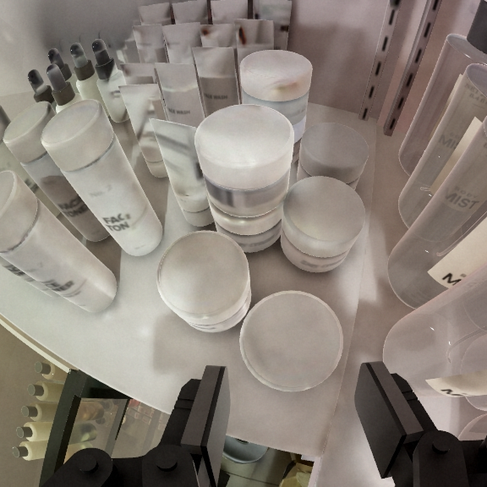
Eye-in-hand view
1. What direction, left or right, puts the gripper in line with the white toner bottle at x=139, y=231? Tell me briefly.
Left, judging by the image.
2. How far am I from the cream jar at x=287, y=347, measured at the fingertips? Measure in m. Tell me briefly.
0.029 m, roughly.
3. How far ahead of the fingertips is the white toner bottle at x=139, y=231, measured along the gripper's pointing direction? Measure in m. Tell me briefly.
About 0.082 m.
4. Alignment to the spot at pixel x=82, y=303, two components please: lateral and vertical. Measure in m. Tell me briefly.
Translate 0.120 m to the left and 0.003 m up.
